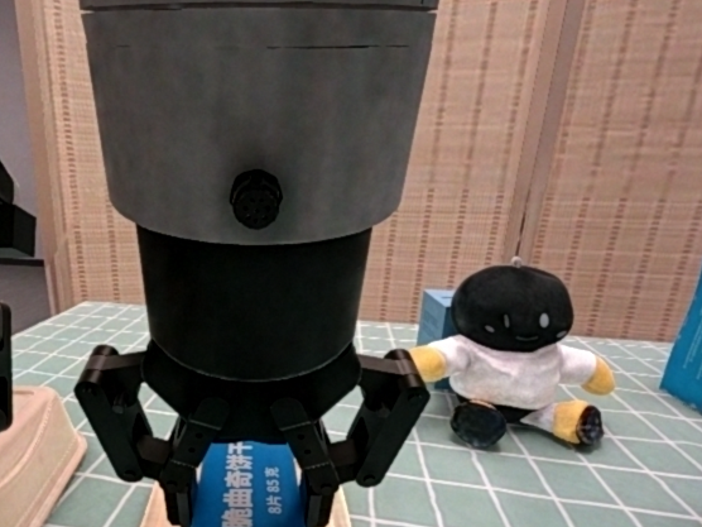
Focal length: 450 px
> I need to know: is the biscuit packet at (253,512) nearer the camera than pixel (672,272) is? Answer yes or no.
yes
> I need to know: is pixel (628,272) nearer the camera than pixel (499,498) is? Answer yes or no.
no
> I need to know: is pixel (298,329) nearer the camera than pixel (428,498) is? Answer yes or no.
yes
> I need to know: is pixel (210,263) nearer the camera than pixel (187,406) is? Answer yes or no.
yes
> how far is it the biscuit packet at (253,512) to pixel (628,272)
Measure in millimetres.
1056
